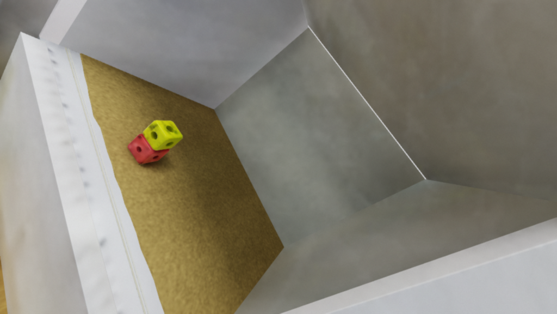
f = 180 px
Report the depth value at the red block at column 138, row 148. Use a full sentence. The red block at column 138, row 148 is at a depth of 0.266m.
Give the depth of pixel column 179, row 119 relative to the camera. Use a full sentence. Along the camera's viewing axis, pixel column 179, row 119 is 0.409m out.
Estimate the true distance between pixel column 203, row 236 and the red block at column 138, row 148. Use a full sentence. In the real scene, pixel column 203, row 236 and the red block at column 138, row 148 are separated by 0.171m, point to point.
Say which is more distant from the camera: pixel column 73, row 118 or pixel column 512, row 120. Use a full sentence. Comparing how far pixel column 73, row 118 and pixel column 512, row 120 are from the camera, the farther is pixel column 73, row 118.
